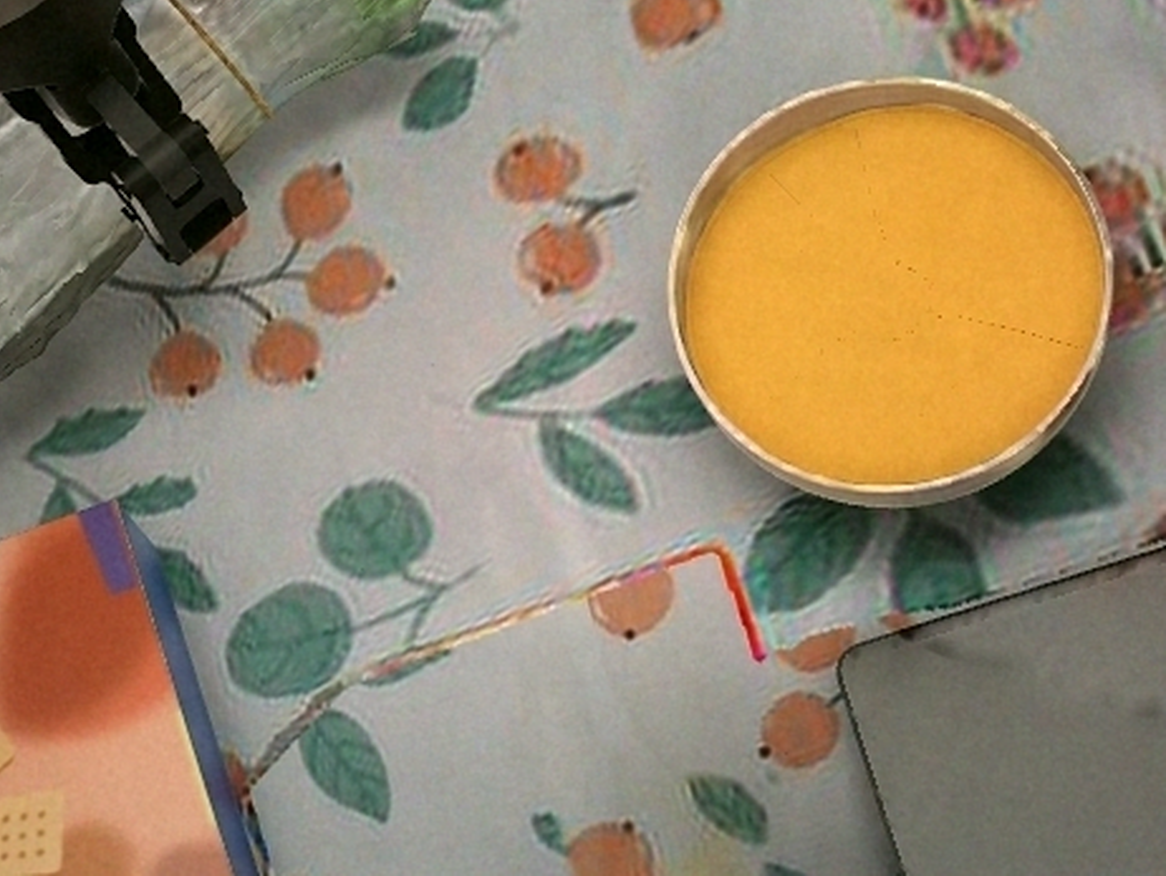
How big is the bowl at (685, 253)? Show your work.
Real size ~ 11.9 cm
Edges: (666, 291), (1113, 291)
Size in pixels = 1113 - 666 = 447 px
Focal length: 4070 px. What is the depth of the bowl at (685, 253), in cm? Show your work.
Depth = focal length * real size / size in pixels = 4070 * 11.9 / 447 = 108.4 cm
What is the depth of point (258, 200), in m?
1.18
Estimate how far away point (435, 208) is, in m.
1.17
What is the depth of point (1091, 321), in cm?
107.9
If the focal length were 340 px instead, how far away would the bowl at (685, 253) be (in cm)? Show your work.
Depth = focal length * real size / size in pixels = 340 * 11.9 / 447 = 9.1 cm
